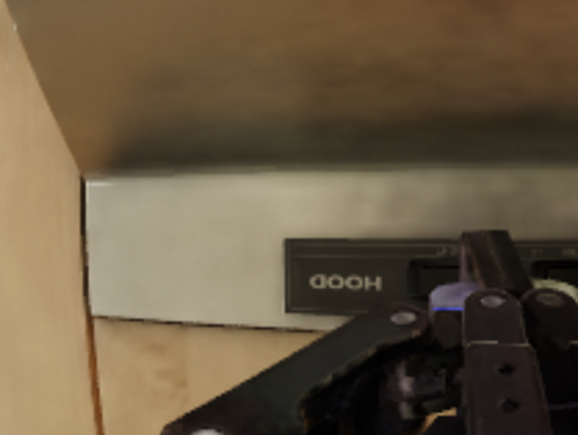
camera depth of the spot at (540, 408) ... 8.0 cm
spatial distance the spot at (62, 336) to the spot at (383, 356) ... 22.5 cm
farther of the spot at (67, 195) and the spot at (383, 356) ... The spot at (67, 195)
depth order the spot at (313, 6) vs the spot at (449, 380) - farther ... The spot at (313, 6)
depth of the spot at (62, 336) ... 28.9 cm
